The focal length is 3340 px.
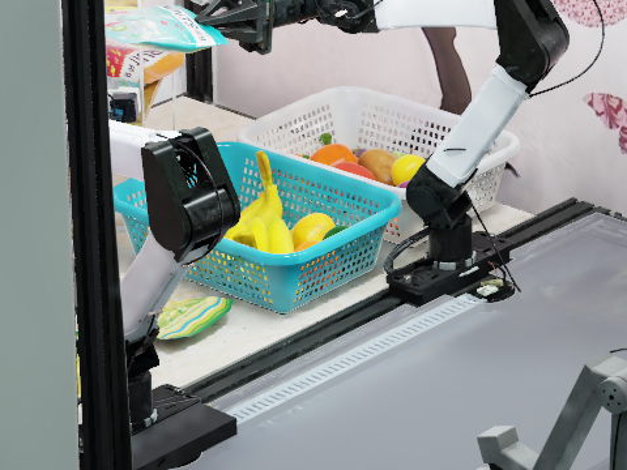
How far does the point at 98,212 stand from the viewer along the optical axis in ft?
11.724

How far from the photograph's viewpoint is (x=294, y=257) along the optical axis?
4.375 meters

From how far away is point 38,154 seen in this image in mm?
3566

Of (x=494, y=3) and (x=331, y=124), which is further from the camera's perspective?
(x=331, y=124)

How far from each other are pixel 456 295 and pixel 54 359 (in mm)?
972

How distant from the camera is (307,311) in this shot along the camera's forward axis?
14.651 ft

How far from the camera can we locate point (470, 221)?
4510 millimetres

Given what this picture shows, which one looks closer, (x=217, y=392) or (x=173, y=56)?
(x=217, y=392)

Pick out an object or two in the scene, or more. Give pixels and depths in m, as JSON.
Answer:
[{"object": "teal plastic basket", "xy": [282, 274], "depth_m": 4.403}, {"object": "white plastic basket", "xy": [336, 98], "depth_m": 4.900}, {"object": "teal candy bag", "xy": [144, 31], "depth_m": 4.279}]

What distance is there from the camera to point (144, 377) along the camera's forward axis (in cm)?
410.3

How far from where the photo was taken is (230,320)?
4444 mm

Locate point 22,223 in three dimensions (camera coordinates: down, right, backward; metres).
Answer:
(-0.012, -0.315, -3.622)

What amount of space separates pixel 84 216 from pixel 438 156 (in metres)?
0.972

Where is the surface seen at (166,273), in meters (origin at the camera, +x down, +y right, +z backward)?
(0.046, -0.174, -3.953)

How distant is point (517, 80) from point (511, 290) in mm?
344

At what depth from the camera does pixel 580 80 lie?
4713mm

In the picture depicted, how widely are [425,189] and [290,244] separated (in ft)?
0.728

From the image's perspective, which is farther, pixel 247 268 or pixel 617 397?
pixel 247 268
